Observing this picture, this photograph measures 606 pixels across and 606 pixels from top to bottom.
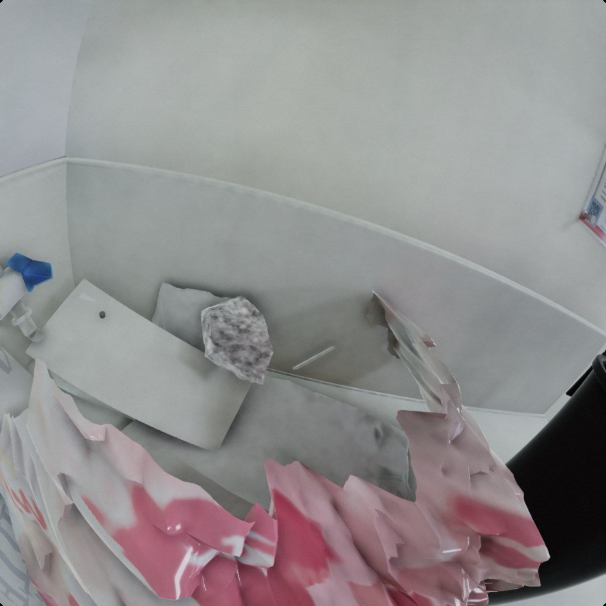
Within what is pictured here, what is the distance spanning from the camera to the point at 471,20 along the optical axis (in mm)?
108

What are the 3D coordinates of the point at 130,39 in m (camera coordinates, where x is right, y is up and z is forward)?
(-0.124, 0.189, 0.123)

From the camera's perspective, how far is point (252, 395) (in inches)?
8.82

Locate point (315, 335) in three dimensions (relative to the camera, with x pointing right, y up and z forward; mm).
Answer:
(11, -27, 242)

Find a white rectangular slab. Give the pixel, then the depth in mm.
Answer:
(148, 382), 173 mm

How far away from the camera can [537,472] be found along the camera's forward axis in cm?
11.4

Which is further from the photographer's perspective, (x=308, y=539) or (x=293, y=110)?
(x=293, y=110)

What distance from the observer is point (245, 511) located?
0.135 meters

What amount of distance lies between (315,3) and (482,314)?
27.0cm

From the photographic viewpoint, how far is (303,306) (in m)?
0.227

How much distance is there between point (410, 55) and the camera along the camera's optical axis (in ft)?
0.433

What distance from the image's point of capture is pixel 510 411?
30.1cm

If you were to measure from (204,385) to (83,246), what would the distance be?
164 millimetres

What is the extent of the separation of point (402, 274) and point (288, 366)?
129 millimetres

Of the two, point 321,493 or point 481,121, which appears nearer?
point 321,493

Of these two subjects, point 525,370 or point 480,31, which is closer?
point 480,31

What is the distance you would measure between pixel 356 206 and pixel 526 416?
363 mm

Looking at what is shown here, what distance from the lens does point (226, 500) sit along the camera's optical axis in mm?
137
